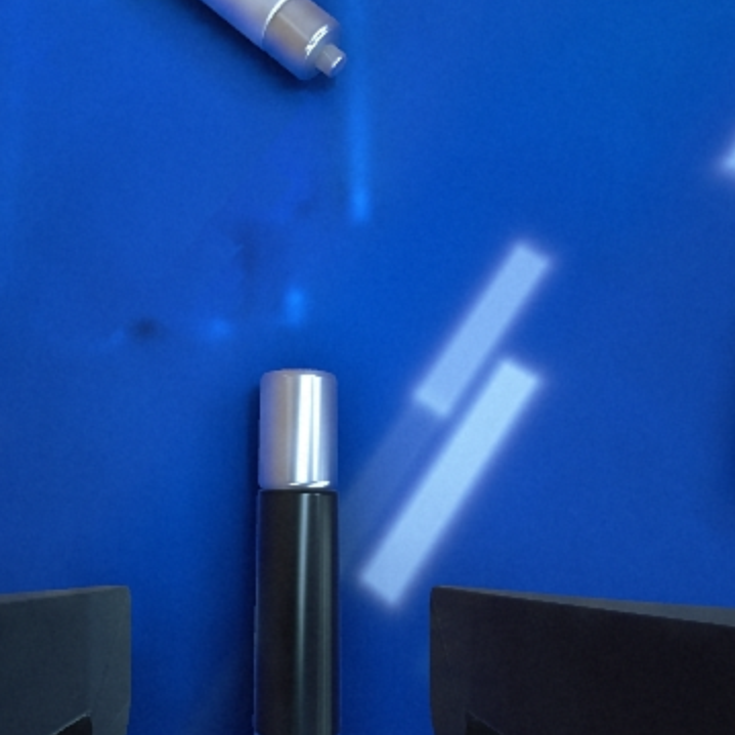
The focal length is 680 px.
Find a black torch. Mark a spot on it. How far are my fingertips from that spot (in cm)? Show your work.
Where the fingertips would meet: pixel (280, 648), depth: about 7.5 cm
Black torch: pixel (306, 471), depth: about 10.1 cm
Ahead = object depth - fingertip depth = 10.1 - 7.5 = 2.6 cm
Right of the fingertips: about 0.4 cm
Down from the fingertips: about -1.2 cm
Total distance = sqrt(ahead^2 + right^2 + down^2) = sqrt(2.6^2 + 0.4^2 + (-1.2)^2) = 2.9 cm
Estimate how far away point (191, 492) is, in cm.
11.3
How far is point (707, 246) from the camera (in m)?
0.124
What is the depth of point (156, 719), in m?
0.103
